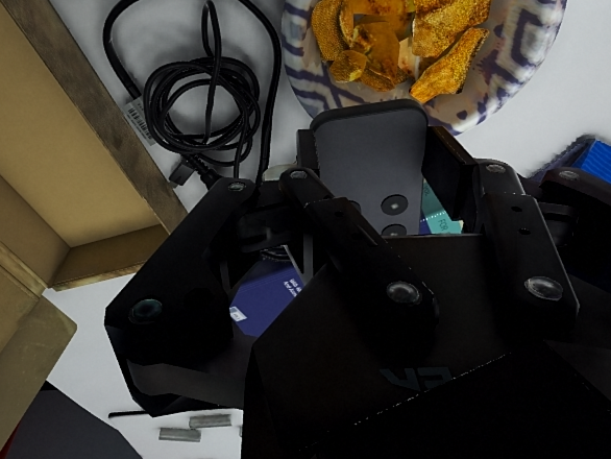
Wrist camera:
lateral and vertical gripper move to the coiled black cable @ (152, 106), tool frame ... 115 millimetres left, 12 millimetres down
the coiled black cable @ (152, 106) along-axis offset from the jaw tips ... 88 millimetres
